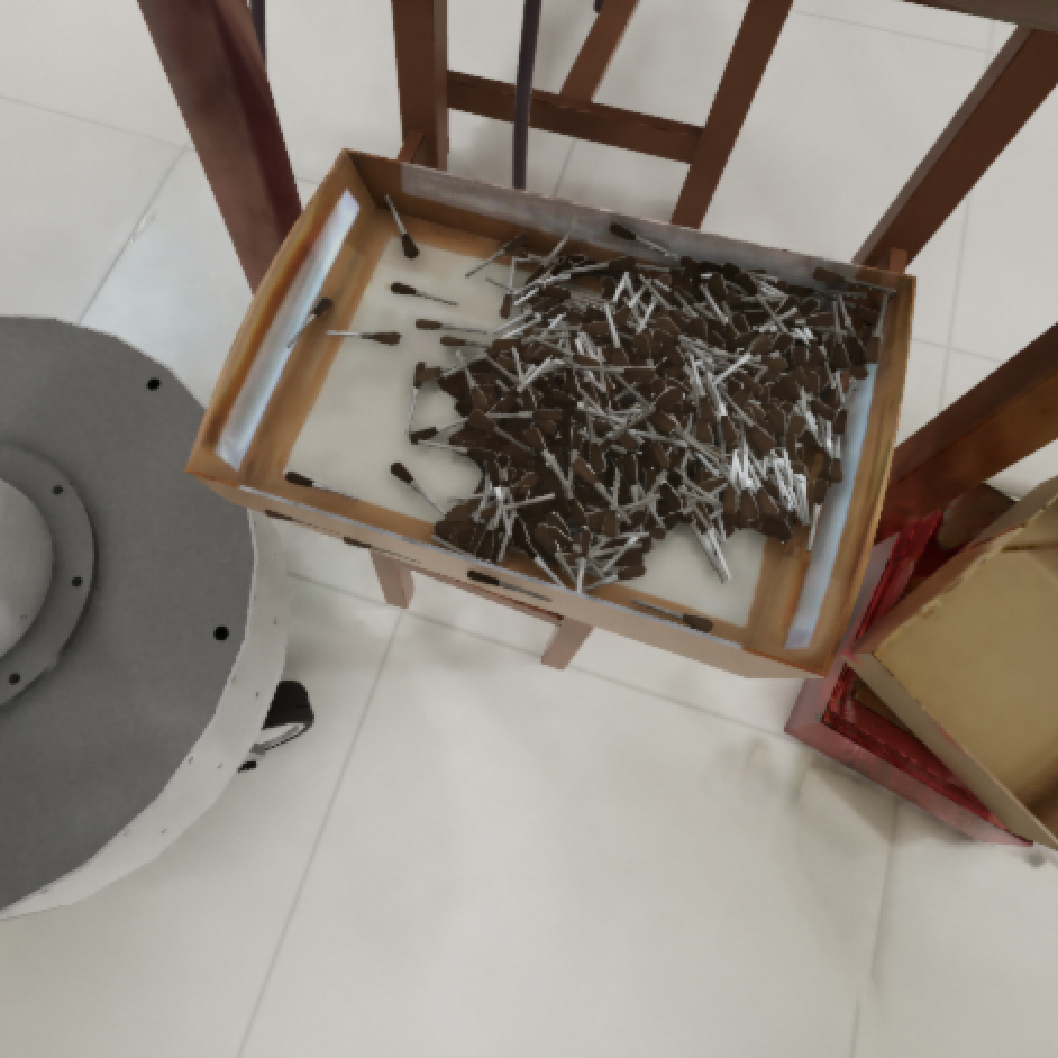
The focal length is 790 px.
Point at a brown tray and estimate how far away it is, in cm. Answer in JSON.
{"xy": [351, 241], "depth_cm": 49.7}
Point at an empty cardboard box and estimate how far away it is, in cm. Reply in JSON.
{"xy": [1027, 625], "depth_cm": 85.1}
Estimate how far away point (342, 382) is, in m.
0.468
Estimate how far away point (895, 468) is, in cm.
72.2
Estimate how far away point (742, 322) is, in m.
0.448
